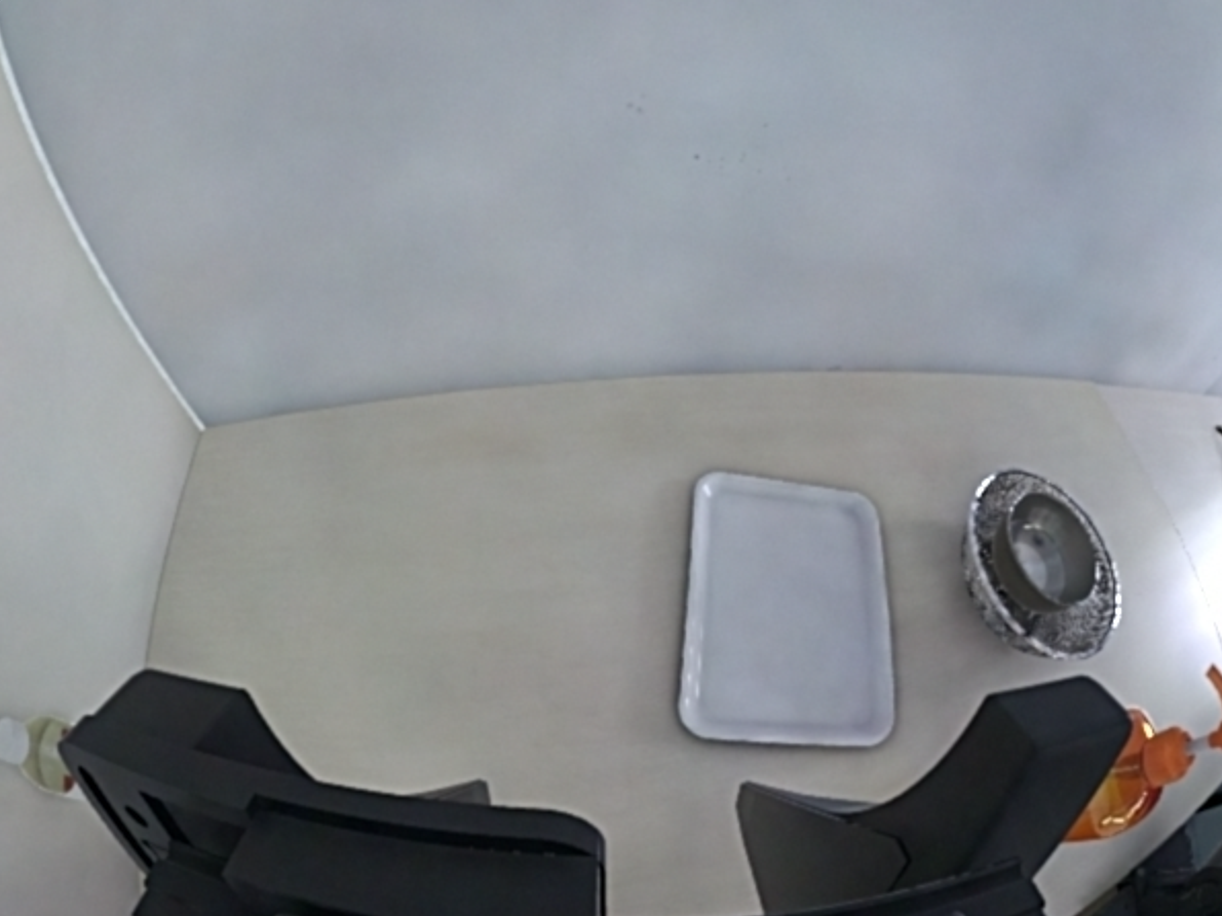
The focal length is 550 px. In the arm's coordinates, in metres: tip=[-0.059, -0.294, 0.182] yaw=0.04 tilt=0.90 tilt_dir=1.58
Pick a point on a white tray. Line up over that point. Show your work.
White tray: at (795, 604)
Spot straight below the gripper: (596, 802)
Offset right in the image ≈ 0.178 m
Offset up in the image ≈ 0.168 m
Image right, in the arm's axes = (cos(yaw), sin(yaw)) = (cos(0.04), sin(0.04)) = (0.999, 0.040)
Image up, in the arm's axes = (-sin(yaw), cos(yaw)) = (-0.040, 0.999)
Move = offset right × image right + offset up × image up = 0.178 × (0.999, 0.040) + 0.168 × (-0.040, 0.999) = (0.171, 0.175) m
New position = tip + move = (-0.059, -0.294) + (0.171, 0.175) = (0.112, -0.119) m
Distance to move = √(0.171² + 0.175²) = 0.245 m
Already lined up (within 0.02 m)? 0.245 ≥ 0.02, so no
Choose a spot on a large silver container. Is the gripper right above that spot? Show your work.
Large silver container: at (972, 543)
Spot straight below the gripper: (596, 802)
Offset right in the image ≈ 0.338 m
Offset up in the image ≈ 0.194 m
Image right, in the arm's axes = (cos(yaw), sin(yaw)) = (cos(0.04), sin(0.04)) = (0.999, 0.040)
Image up, in the arm's axes = (-sin(yaw), cos(yaw)) = (-0.040, 0.999)
Move = offset right × image right + offset up × image up = 0.338 × (0.999, 0.040) + 0.194 × (-0.040, 0.999) = (0.330, 0.207) m
New position = tip + move = (-0.059, -0.294) + (0.330, 0.207) = (0.271, -0.087) m
Distance to move = √(0.330² + 0.207²) = 0.390 m
Lined up (within 0.02 m)? 0.390 ≥ 0.02, so no
